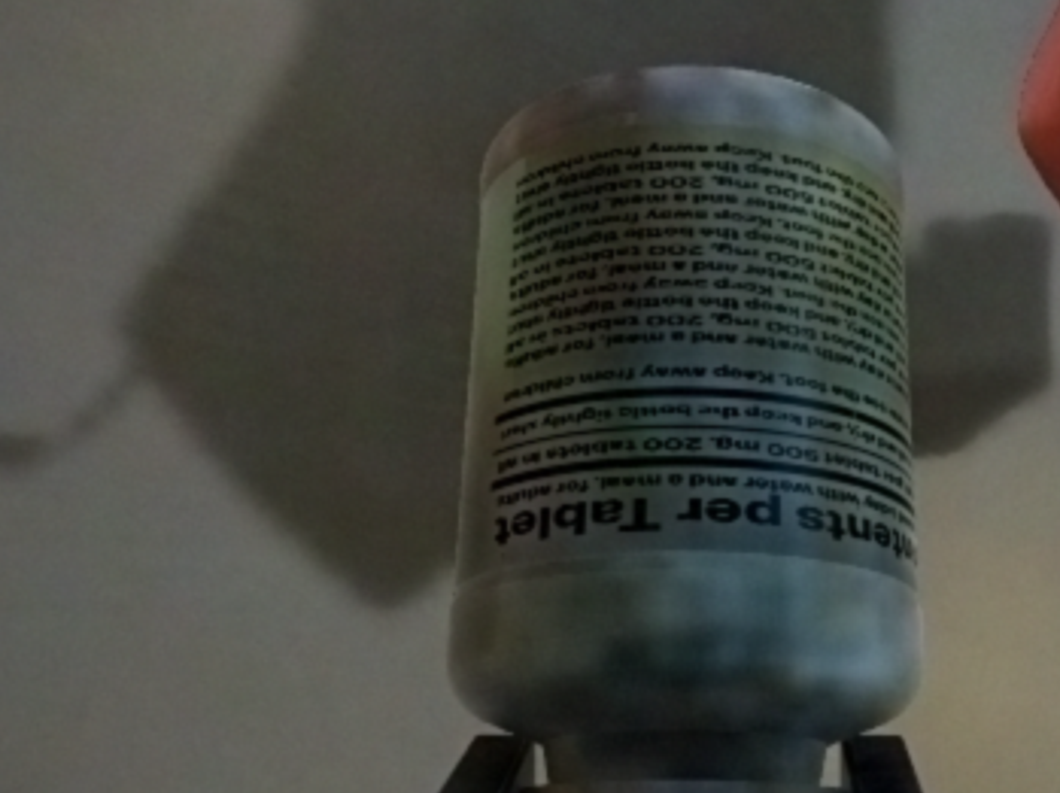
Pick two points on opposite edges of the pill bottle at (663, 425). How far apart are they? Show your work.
True size ~ 5.2 cm
Opposite edges: (465, 423), (911, 428)
Size in pixels = sqrt((911 - 465)**2 + (428 - 423)**2) = 446 px
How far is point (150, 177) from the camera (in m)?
0.301
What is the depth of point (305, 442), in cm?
30.0
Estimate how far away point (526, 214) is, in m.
0.171
